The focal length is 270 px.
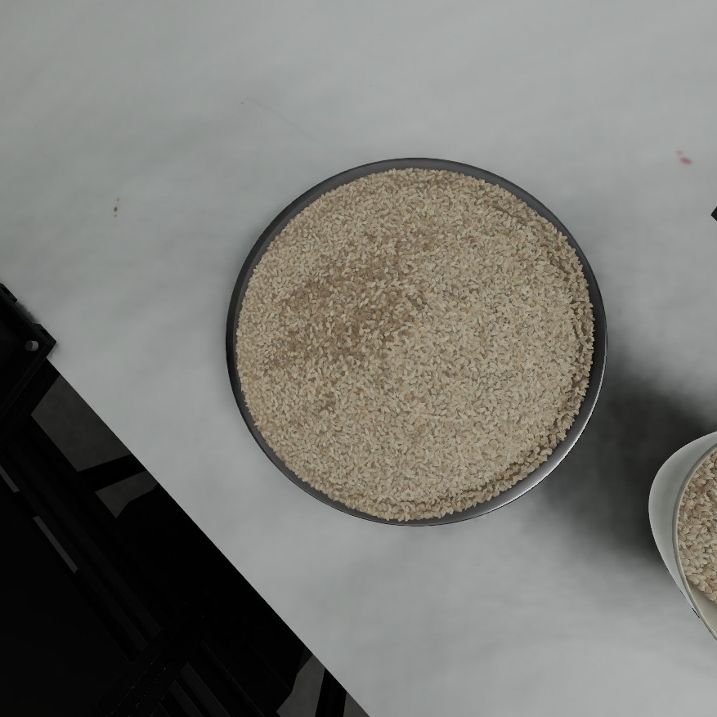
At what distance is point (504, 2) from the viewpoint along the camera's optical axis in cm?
21.2

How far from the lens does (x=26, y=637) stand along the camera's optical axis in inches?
9.83

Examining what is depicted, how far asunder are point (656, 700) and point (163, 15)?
0.673 meters

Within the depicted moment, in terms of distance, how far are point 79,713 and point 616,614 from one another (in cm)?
44.1

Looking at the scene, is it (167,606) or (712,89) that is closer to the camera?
(712,89)

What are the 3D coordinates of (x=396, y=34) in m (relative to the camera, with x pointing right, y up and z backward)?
(0.027, 0.278, -0.218)

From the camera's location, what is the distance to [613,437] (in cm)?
19.9

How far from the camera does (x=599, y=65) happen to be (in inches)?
8.07

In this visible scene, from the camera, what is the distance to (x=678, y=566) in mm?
144

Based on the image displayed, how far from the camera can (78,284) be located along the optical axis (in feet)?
0.780

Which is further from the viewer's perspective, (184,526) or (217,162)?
(184,526)

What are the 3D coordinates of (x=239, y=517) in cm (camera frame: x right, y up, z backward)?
(-10.0, -12.4, -21.8)

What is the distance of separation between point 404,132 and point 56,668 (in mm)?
569

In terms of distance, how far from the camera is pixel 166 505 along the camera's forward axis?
50.6 cm

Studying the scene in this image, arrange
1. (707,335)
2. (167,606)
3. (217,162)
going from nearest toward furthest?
(707,335) < (217,162) < (167,606)

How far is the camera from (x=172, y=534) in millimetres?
473

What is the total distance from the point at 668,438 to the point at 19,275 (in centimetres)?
56.6
